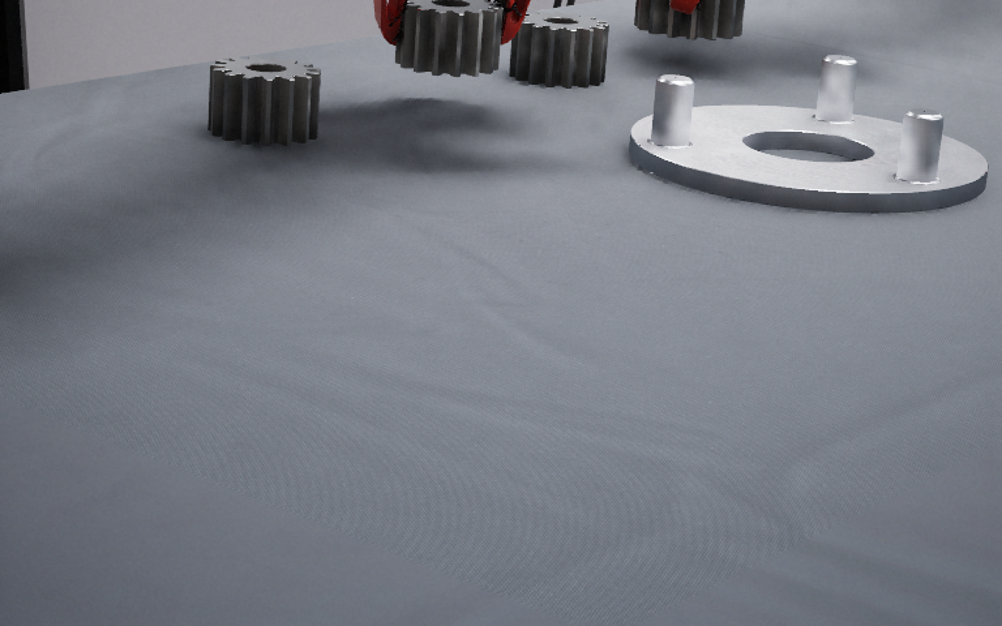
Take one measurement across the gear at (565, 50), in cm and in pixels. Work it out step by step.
Physical size: about 4.1 cm
Opposite edges: (511, 46), (606, 54)
Size in pixels = sqrt((606 - 511)^2 + (54 - 46)^2) = 95 px
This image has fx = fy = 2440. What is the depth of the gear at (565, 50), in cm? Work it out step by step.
Depth = focal length * physical size / size in pixels = 2440 * 4.1 / 95 = 105.3 cm
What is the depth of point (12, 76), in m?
1.319
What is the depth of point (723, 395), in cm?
67.7
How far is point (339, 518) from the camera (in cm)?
57.3
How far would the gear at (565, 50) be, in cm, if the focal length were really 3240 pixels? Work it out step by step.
Depth = focal length * physical size / size in pixels = 3240 * 4.1 / 95 = 139.8 cm
